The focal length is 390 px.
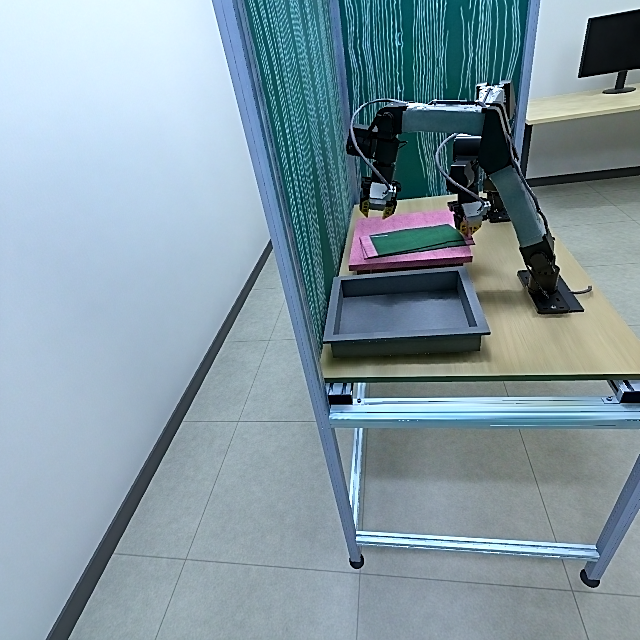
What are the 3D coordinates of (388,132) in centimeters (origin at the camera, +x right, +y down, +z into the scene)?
(16.0, -43.7, 91.9)

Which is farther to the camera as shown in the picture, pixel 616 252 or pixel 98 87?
pixel 616 252

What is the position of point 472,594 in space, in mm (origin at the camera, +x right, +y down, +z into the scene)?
(442, 795, 1144)

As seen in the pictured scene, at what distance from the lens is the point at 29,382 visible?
1146 mm

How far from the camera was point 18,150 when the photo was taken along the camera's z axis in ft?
3.769

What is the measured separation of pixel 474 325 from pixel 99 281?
1.280 meters

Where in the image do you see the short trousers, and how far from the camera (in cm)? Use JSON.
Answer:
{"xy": [432, 241], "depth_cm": 117.8}

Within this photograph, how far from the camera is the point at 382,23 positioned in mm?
1428

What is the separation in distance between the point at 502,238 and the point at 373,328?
61.7 centimetres

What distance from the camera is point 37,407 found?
116.7 cm

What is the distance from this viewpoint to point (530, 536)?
1244 millimetres

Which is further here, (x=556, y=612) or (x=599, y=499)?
(x=599, y=499)

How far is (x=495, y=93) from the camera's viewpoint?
1.088 metres

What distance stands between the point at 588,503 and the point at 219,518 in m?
1.271

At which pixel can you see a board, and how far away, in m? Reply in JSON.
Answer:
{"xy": [416, 219], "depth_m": 1.354}

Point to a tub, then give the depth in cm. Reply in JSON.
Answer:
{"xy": [395, 314], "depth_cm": 103.6}

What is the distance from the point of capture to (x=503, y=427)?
2.610 ft

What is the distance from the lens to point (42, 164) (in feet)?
4.018

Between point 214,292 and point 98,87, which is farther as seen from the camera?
point 214,292

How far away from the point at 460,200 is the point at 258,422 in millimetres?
1264
